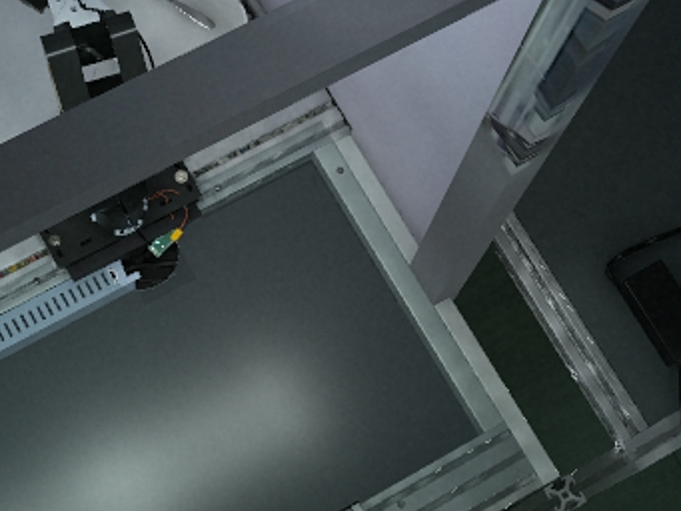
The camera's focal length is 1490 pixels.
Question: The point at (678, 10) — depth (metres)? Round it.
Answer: It's about 2.0 metres away.

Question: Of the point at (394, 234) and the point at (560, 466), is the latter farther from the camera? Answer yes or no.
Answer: Yes

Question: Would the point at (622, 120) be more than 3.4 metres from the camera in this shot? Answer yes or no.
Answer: No

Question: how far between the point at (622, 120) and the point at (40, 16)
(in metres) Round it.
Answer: approx 0.8 metres

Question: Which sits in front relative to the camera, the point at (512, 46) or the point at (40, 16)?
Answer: Closer: the point at (512, 46)

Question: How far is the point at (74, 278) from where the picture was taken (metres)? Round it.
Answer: 1.8 metres or so.

